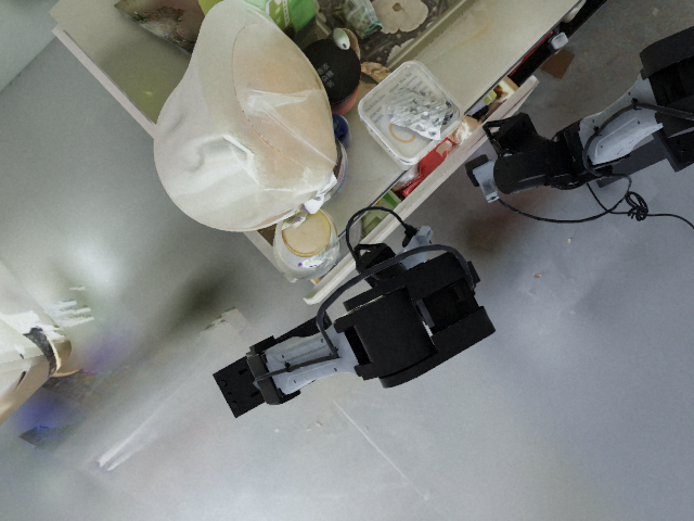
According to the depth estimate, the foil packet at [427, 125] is 28 inches from the camera.
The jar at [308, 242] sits 27 inches from the camera.
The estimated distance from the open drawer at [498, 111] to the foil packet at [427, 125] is 11 inches.
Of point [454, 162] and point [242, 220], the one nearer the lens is point [242, 220].
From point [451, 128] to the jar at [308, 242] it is 10 inches.
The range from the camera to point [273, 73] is 24 inches.
